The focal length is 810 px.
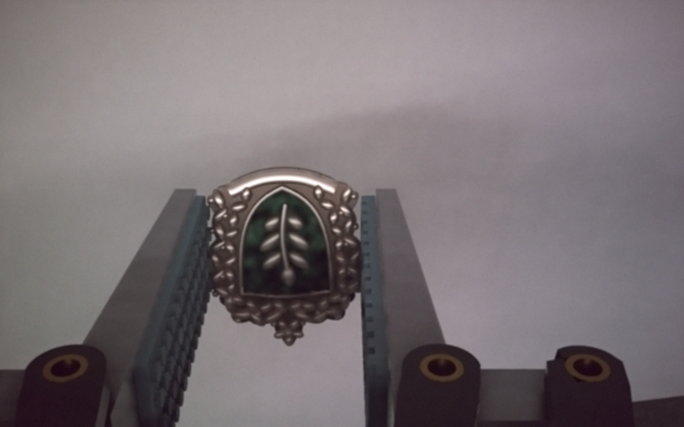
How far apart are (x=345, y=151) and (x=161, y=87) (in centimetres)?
6.0

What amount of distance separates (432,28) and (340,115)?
39 millimetres

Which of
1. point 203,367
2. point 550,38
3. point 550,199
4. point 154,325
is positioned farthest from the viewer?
point 203,367

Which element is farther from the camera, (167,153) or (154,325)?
(167,153)

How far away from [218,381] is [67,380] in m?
0.198

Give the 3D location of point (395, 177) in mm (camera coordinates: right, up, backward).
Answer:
(17, 12, -264)

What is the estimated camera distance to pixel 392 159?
0.858 feet

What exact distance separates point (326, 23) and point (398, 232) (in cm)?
10.3

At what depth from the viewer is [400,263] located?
5.83 inches

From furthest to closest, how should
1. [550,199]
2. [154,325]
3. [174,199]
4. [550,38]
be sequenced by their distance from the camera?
[550,199]
[550,38]
[174,199]
[154,325]

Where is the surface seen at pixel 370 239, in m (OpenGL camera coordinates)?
(0.005, -0.005, -0.158)

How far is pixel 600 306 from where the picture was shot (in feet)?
0.945

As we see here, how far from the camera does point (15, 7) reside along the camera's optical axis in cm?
23.8

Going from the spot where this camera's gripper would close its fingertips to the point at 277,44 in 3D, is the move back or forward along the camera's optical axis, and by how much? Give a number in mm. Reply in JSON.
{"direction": "forward", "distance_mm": 65}

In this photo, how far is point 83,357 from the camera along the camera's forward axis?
114mm

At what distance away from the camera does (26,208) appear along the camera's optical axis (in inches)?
10.61

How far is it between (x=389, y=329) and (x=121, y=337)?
0.139 feet

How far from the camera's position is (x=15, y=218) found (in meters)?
0.271

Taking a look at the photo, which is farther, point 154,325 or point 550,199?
point 550,199

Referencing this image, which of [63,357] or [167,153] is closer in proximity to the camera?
[63,357]

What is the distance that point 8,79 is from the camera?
0.816 feet

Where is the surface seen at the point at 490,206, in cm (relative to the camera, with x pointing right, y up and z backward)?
(4.9, 0.2, -26.9)

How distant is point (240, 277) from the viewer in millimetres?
177

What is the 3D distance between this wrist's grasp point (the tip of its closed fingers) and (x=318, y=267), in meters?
0.009

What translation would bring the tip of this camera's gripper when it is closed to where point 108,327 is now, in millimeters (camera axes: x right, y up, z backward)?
(-25, -12, 49)

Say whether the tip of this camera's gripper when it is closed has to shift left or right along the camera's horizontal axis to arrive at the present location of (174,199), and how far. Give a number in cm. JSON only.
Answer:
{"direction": "left", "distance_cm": 2.3}
